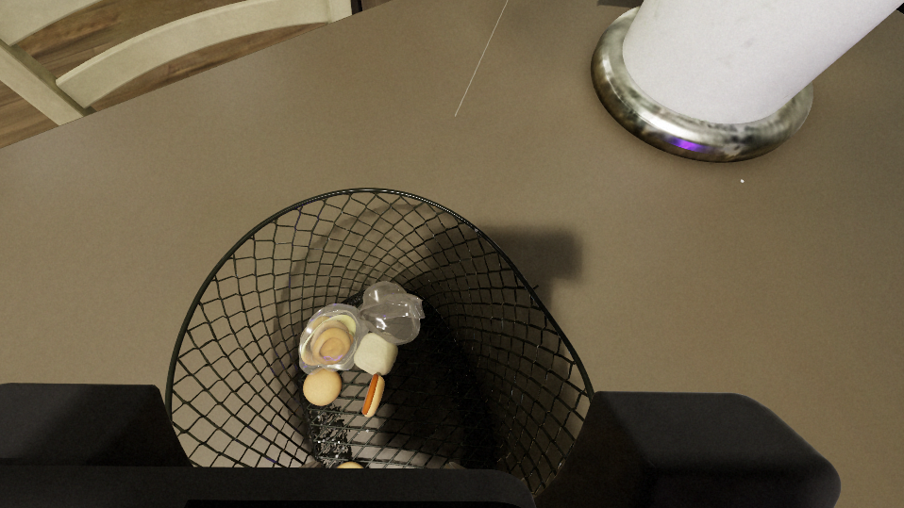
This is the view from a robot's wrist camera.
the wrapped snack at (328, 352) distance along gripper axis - 117 mm
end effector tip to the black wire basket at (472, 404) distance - 144 mm
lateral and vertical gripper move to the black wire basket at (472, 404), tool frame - right by 53 mm, then down by 74 mm
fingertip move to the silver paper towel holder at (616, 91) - right by 194 mm, then up by 114 mm, then forward by 265 mm
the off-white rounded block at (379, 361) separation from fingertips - 134 mm
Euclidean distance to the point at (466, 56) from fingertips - 370 mm
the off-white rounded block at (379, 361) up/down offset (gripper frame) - down by 50 mm
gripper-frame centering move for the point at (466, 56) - right by 74 mm, then up by 146 mm
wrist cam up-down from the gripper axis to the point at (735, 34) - up by 153 mm
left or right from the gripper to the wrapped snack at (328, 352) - left
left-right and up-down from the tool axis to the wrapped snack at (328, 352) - left by 38 mm, then down by 38 mm
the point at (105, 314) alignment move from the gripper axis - left by 210 mm, then down by 39 mm
